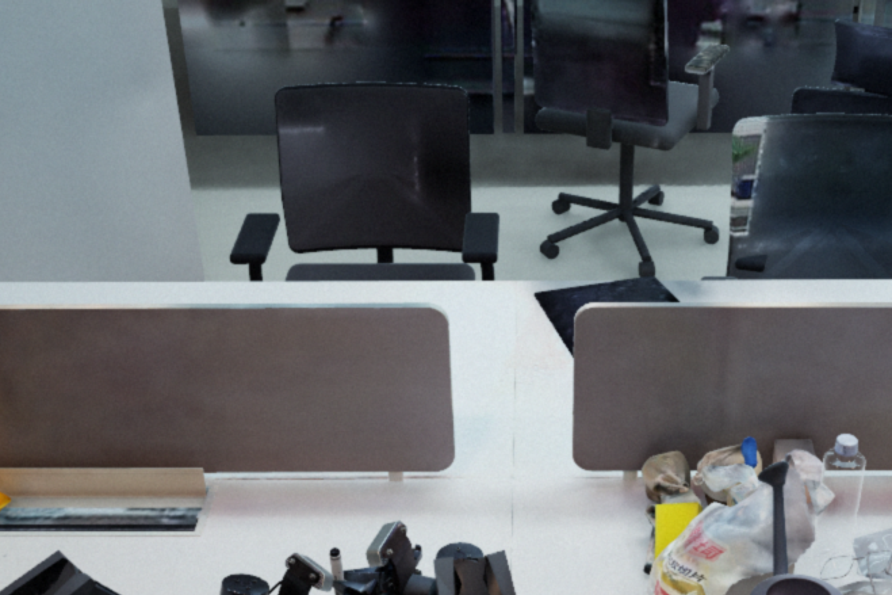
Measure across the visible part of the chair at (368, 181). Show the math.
Physical size ≈ 48.3 cm
Edges: (280, 183), (470, 180)
Size in the image = √((470 − 280)² + (183 − 180)²) = 190 px
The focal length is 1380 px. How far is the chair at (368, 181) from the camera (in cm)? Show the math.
Depth = focal length × physical size ÷ size in the image = 1380 × 48.3 ÷ 190 = 350.8 cm
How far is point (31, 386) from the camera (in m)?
2.24
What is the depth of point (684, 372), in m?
2.24
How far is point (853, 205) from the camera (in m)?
3.20
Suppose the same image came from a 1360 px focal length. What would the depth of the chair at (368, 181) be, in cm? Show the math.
Depth = focal length × physical size ÷ size in the image = 1360 × 48.3 ÷ 190 = 345.7 cm
